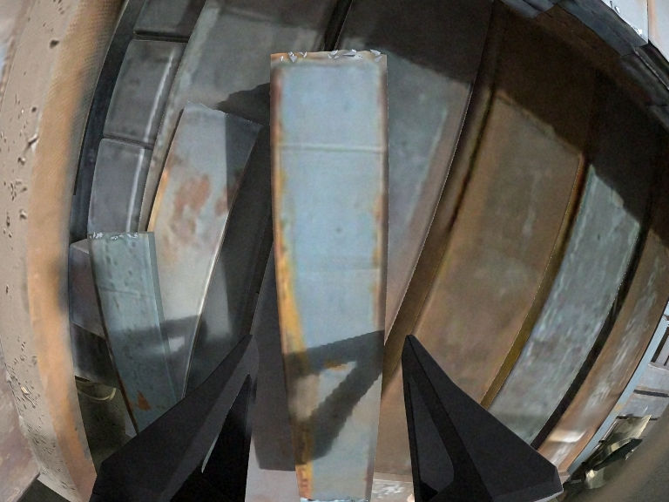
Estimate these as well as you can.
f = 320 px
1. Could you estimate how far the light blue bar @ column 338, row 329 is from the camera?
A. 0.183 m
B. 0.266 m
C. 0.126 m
C.
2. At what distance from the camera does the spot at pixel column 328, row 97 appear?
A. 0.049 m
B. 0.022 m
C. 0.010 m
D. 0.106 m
D.
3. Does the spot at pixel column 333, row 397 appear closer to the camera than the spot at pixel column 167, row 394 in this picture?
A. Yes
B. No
A.
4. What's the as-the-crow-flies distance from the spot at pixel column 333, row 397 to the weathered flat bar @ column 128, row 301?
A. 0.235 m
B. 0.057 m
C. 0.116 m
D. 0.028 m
C.
